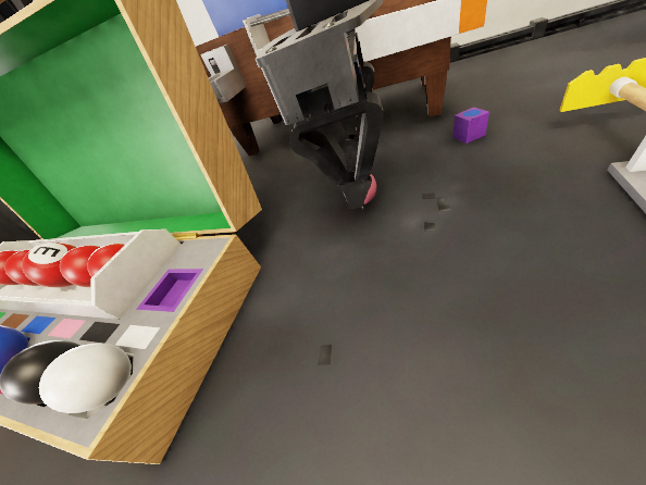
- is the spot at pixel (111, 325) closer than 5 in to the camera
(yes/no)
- no
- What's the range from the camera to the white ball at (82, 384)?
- Depth: 4.2 in.
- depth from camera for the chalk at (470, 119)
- The camera is 9.2 in from the chalk at (470, 119).
